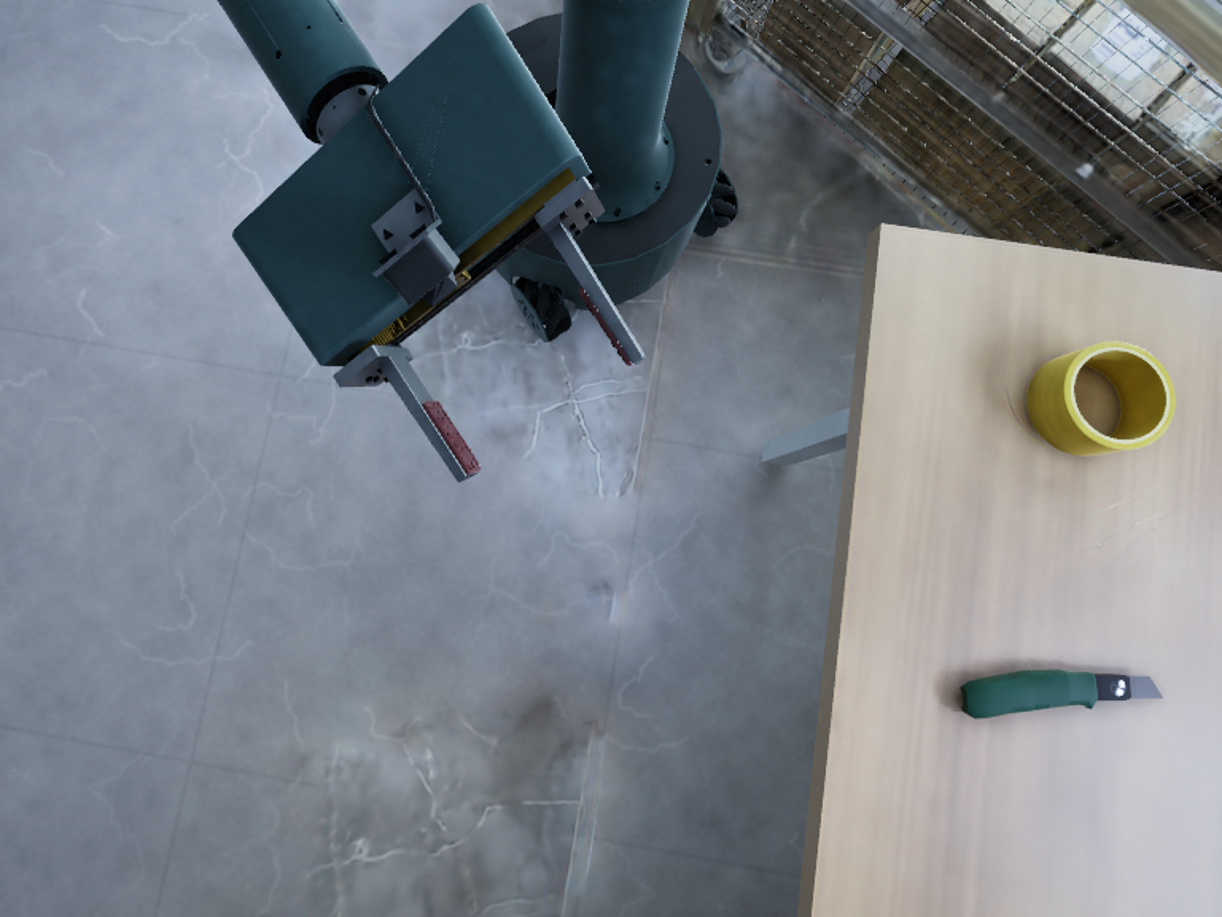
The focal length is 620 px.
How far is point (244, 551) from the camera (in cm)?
128.9
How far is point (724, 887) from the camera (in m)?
1.20
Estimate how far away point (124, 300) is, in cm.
135.8
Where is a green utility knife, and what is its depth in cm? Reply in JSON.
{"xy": [1057, 686], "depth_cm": 50.7}
